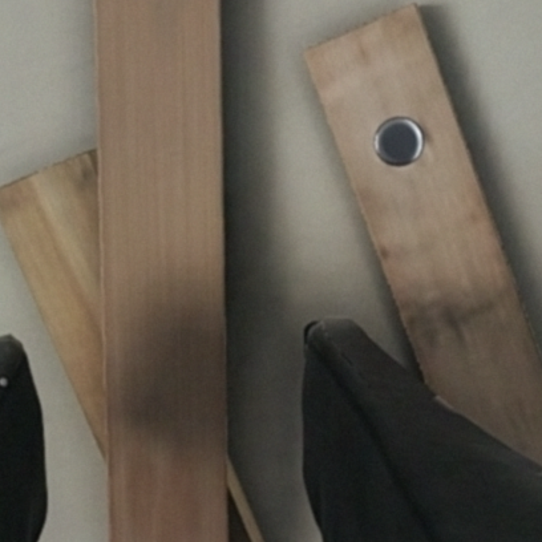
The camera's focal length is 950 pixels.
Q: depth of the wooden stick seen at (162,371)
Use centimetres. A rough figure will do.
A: Roughly 14 cm.
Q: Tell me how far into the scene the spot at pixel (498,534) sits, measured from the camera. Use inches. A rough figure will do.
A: Somewhere near 3 in.
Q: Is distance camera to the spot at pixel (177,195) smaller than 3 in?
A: no
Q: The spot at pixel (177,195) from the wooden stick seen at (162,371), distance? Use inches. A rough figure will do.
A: Estimated: 1 in.
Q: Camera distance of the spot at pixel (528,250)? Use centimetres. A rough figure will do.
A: Looks like 15 cm.
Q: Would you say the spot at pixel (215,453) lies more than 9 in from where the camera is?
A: no
